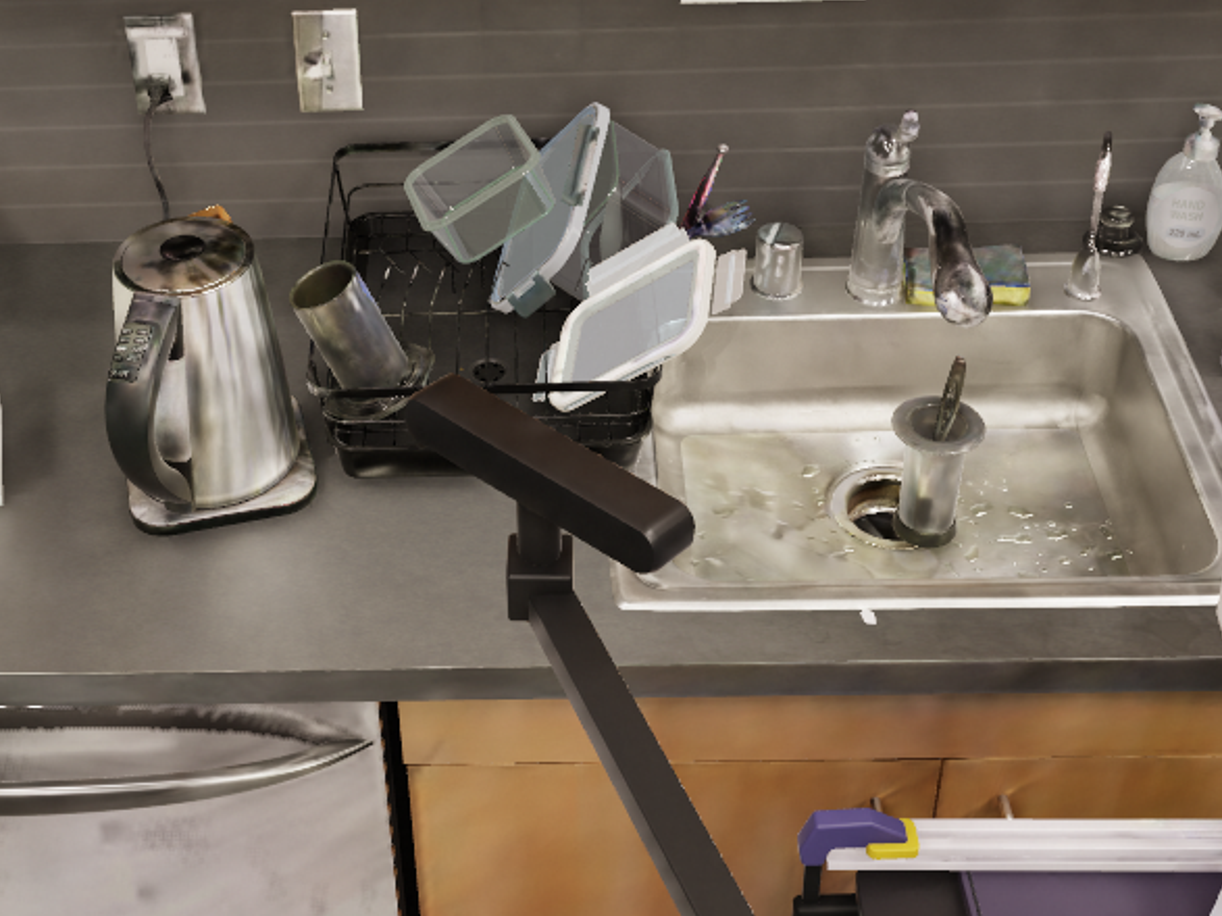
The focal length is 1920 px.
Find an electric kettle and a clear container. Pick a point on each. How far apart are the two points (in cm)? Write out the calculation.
Electric kettle: at (186, 342), depth ≈ 158.0 cm
Clear container: at (473, 190), depth ≈ 194.0 cm
Difference across the image ≈ 27.7 cm
Depth difference = 194.0 − 158.0 = 36.0 cm
Total distance = √(difference across the image² + depth difference²) = √(27.7² + 36.0²) = 45.4 cm
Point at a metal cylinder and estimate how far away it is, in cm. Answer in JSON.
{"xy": [327, 321], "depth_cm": 163.5}
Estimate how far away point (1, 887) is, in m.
1.711
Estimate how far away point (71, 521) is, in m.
1.694
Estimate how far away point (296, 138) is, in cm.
196.5
